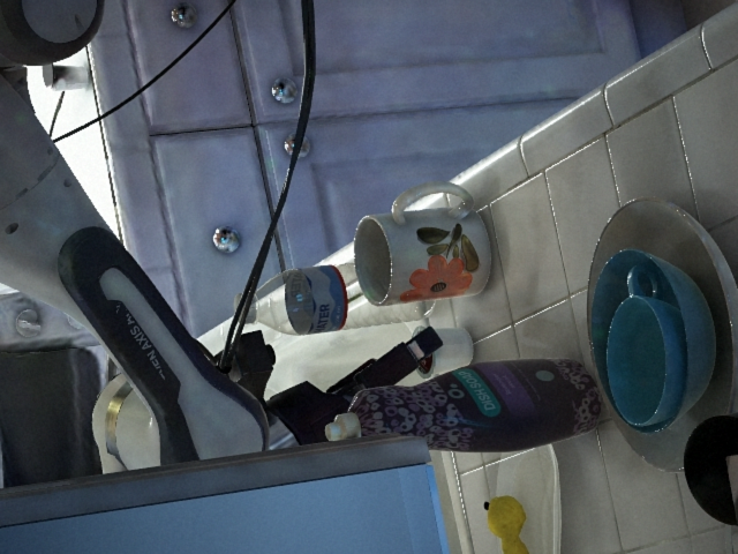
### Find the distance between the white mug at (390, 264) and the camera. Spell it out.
Two hundred thirty centimetres.

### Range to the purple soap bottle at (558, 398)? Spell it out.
Two hundred eight centimetres.

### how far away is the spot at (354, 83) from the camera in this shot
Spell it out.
Three hundred thirty-four centimetres.

